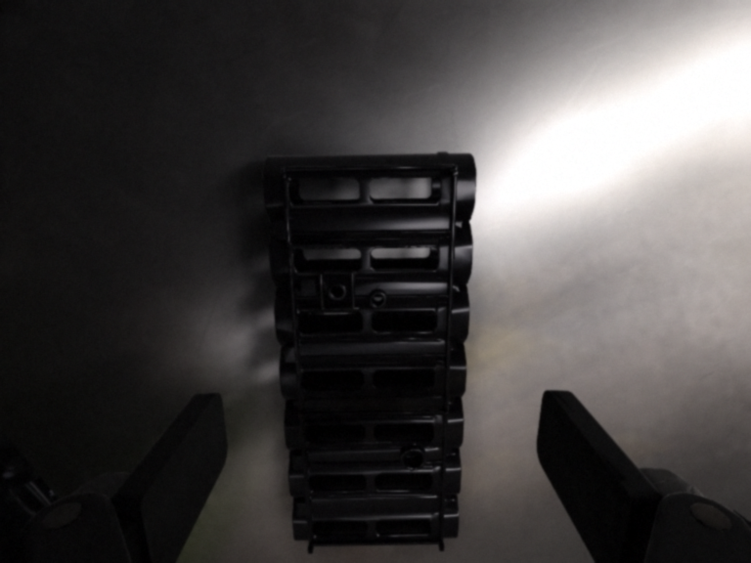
end effector to pixel (245, 467) axial (cm)	3.7
tool tip to pixel (60, 53) (cm)	15.0
pixel (441, 381) forward offset from the gripper tips along the tool axis (cm)	1.7
Image vertical correction to aim the fingers at pixel (245, 467)	down
left or right from the fingertips to pixel (245, 467)	left
sideways offset of pixel (441, 381) from fingertips (cm)	right: 2.1
